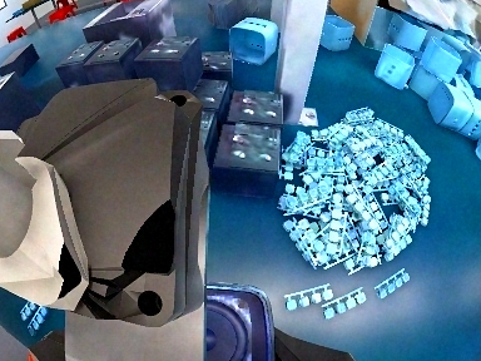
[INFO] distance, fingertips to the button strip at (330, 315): 138 millimeters
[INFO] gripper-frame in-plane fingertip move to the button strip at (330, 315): 113 millimeters to the right, 38 millimeters down
